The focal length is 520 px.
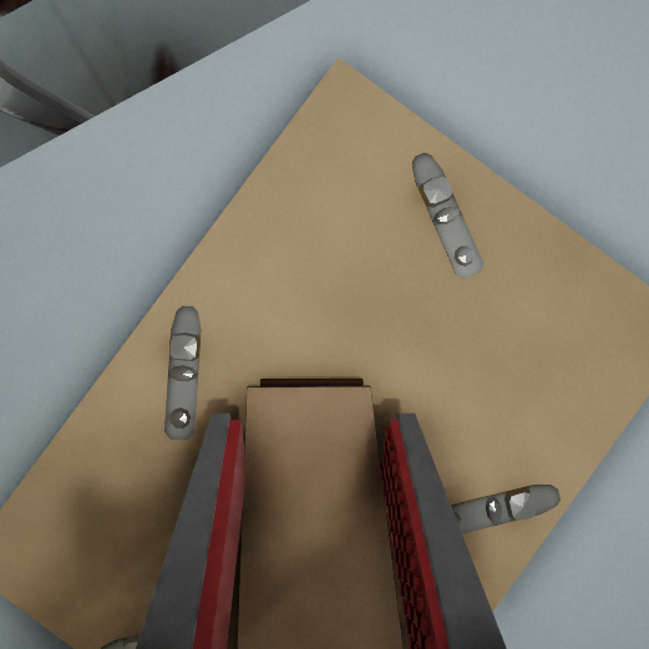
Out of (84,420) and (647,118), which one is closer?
(84,420)

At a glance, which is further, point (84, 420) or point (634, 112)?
point (634, 112)

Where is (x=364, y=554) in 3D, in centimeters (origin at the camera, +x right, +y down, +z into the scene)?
(1.1, 6.3, 14.6)

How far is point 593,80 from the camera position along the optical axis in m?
0.164

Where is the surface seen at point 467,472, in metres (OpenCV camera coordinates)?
(0.040, 0.042, 0.151)

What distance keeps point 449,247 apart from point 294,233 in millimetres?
44

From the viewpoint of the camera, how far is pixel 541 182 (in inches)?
6.46

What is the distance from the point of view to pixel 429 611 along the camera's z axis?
96 mm

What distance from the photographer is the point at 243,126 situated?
0.519ft

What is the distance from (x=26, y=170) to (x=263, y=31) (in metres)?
0.085

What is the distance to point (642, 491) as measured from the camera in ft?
0.554

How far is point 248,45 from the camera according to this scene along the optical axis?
0.517 ft

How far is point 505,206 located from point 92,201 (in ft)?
0.405

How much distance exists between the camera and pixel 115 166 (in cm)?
15.6

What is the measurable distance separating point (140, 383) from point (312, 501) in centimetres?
5.8

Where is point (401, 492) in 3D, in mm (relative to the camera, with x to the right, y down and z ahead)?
(17, 37, 118)

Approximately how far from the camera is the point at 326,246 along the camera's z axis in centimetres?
14.7

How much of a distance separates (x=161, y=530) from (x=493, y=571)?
3.70 inches

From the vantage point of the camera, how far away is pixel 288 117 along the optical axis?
159mm

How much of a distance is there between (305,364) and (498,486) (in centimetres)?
6.4
